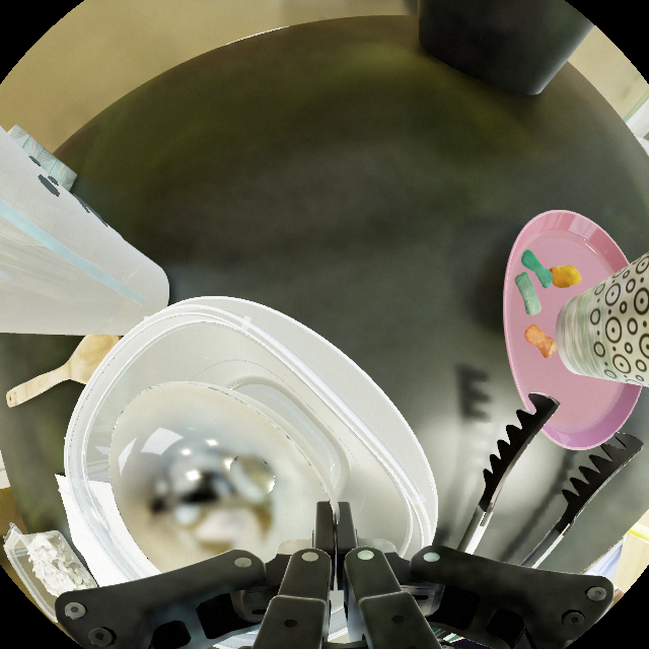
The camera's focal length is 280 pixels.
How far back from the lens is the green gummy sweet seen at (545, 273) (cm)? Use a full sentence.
The image puts the green gummy sweet seen at (545, 273) at a depth of 15.8 centimetres.

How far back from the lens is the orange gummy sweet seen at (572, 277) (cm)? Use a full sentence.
The image puts the orange gummy sweet seen at (572, 277) at a depth of 15.4 centimetres.

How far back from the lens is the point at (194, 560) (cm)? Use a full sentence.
The image puts the point at (194, 560) at a depth of 10.8 centimetres.

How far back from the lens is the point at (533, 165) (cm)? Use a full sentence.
The image puts the point at (533, 165) at a depth of 18.0 centimetres.

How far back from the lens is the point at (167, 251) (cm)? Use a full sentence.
The image puts the point at (167, 251) at a depth of 19.5 centimetres.

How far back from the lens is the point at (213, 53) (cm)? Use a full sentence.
The image puts the point at (213, 53) at a depth of 25.1 centimetres.

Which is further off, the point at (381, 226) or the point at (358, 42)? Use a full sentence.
Of the two, the point at (381, 226) and the point at (358, 42), the farther is the point at (358, 42).

